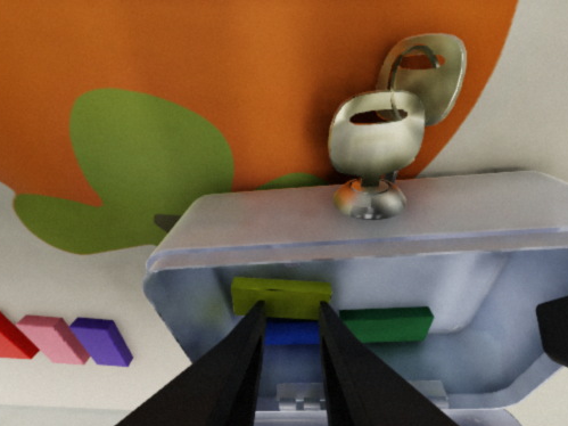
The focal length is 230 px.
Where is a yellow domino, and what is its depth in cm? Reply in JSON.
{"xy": [244, 295], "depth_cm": 10.1}
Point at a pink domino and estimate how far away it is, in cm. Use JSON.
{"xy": [62, 347], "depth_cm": 14.0}
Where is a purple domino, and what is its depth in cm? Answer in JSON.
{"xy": [101, 337], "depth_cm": 13.3}
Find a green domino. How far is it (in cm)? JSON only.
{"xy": [418, 324], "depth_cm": 11.1}
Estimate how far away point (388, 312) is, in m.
0.112
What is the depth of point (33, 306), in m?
0.128
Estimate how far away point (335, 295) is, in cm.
11.0
